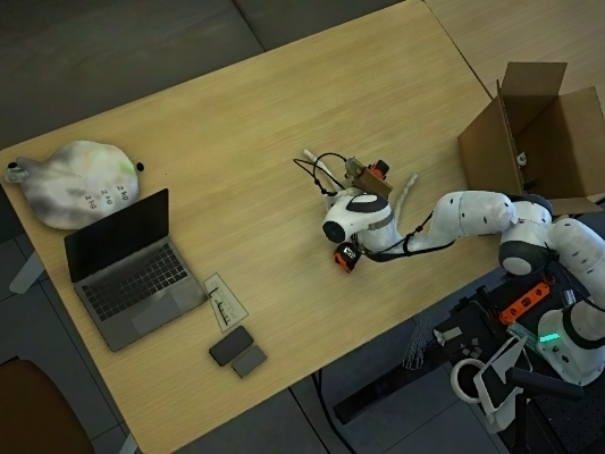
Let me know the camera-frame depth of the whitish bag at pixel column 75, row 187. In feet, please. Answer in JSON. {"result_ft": 7.3}
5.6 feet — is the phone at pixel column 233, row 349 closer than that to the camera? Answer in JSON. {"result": false}
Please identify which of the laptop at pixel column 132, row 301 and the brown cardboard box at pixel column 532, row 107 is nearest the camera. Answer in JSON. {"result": "laptop"}
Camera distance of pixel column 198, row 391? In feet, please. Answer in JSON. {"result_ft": 7.1}
